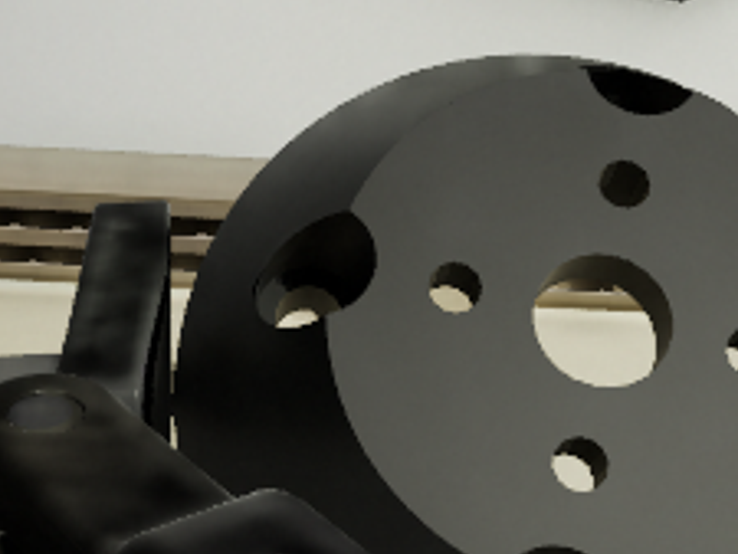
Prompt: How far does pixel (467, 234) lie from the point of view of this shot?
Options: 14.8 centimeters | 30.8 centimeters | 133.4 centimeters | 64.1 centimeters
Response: 14.8 centimeters

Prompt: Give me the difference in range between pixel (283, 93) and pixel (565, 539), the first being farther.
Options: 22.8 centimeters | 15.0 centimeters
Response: 22.8 centimeters

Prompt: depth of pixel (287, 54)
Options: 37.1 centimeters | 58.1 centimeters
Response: 37.1 centimeters

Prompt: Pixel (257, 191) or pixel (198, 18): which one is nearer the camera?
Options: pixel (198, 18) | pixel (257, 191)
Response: pixel (257, 191)

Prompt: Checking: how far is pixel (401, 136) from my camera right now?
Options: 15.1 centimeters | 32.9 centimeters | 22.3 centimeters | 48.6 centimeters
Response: 15.1 centimeters

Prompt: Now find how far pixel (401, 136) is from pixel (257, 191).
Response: 2.4 centimeters

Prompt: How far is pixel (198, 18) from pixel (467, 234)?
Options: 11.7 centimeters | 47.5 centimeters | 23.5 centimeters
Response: 23.5 centimeters

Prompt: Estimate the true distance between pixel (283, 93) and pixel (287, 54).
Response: 1.0 centimeters

